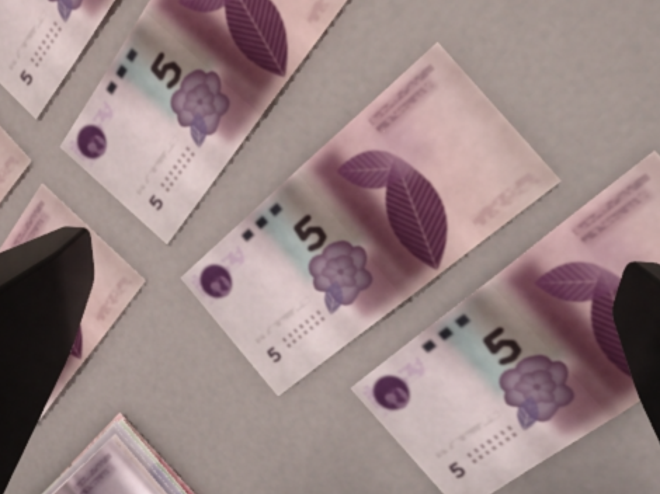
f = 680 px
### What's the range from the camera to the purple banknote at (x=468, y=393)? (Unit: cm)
It's about 25.9 centimetres away.

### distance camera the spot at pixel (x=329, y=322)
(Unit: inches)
It's 10.5 inches away.

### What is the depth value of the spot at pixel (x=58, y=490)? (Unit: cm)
30.7 centimetres.

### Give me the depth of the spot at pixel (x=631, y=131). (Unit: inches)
Close to 9.0 inches.

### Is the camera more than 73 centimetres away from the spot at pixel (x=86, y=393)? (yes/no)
No

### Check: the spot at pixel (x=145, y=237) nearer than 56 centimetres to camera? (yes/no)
Yes

